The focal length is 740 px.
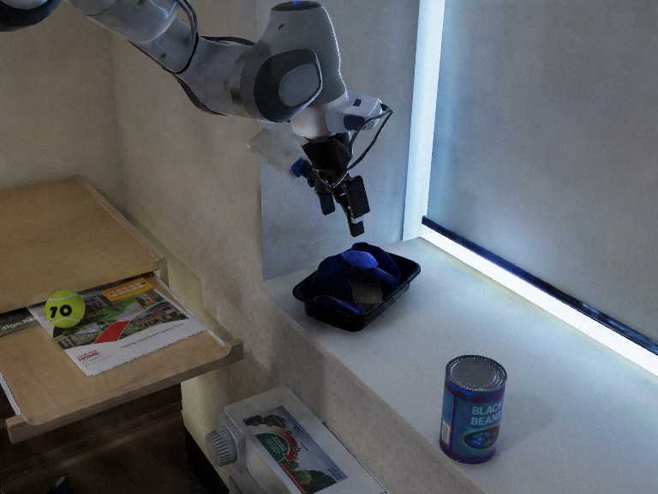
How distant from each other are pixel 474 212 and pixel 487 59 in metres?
0.272

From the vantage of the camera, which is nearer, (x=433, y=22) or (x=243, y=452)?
(x=243, y=452)

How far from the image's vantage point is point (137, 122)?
5.696ft

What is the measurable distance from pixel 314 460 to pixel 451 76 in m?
0.696

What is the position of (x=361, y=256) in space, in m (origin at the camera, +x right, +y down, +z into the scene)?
(0.054, 0.016, 1.205)

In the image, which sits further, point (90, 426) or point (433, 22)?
point (90, 426)

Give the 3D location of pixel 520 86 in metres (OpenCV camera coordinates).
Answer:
(0.305, -0.256, 1.183)

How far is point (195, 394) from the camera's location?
183.3 centimetres

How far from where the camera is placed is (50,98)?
176.8 cm

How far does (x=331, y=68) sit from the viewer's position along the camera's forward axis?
1.002 m

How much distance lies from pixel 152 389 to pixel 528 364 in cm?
58.7

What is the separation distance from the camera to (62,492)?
2.844ft

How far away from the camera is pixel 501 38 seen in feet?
3.917

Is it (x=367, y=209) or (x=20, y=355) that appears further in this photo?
(x=20, y=355)

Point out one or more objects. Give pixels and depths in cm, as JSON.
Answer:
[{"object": "printed leaflet", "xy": [282, 436], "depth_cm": 120.5}, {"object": "yellow green tennis ball", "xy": [72, 311], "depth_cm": 128.3}, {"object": "blue can", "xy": [477, 390], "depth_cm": 86.5}, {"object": "open wooden drawer", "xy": [60, 384], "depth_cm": 117.6}, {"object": "blue sock", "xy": [331, 272], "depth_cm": 121.3}]

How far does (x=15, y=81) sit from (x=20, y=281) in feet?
1.852

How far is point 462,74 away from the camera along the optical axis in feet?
4.228

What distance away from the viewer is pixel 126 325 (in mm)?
1328
